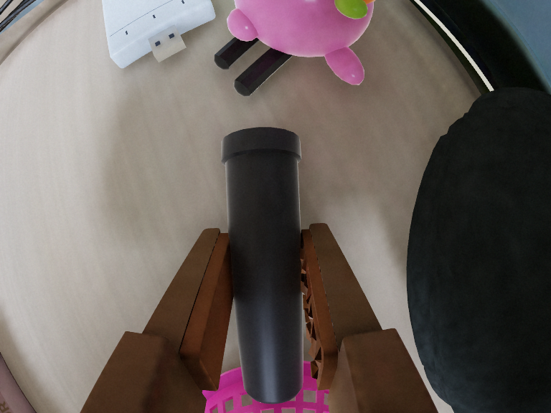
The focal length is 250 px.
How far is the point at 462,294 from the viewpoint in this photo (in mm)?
31

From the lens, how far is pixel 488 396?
0.024 m

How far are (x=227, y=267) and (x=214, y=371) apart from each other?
23mm

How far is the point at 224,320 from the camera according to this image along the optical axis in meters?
0.045

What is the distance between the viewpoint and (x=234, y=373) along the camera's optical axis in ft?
0.224

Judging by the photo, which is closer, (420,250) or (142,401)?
(142,401)

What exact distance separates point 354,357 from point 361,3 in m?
0.069

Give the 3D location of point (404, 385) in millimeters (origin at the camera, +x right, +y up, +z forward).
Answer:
(13, -18, 19)

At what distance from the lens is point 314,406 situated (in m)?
0.056

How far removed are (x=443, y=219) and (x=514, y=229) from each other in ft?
0.044

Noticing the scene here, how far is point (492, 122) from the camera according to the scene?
31 mm

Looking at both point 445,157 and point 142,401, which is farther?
point 445,157

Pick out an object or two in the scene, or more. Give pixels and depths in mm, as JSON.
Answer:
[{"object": "black tube", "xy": [277, 315], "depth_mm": 51}]

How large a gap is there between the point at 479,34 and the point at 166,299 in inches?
4.96

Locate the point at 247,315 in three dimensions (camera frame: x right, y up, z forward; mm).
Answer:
(-6, -24, 52)

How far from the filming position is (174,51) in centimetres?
7.8

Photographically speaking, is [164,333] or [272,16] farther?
[272,16]

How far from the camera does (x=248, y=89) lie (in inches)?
2.86
